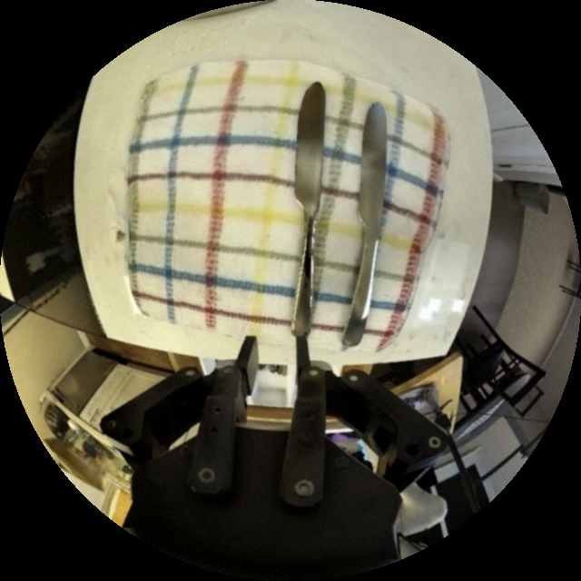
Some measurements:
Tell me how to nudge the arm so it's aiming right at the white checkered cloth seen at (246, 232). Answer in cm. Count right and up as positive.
-2.4, 8.0
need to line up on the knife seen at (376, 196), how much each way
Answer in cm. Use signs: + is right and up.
7.4, 11.0
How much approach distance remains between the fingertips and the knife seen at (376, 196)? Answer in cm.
2.2
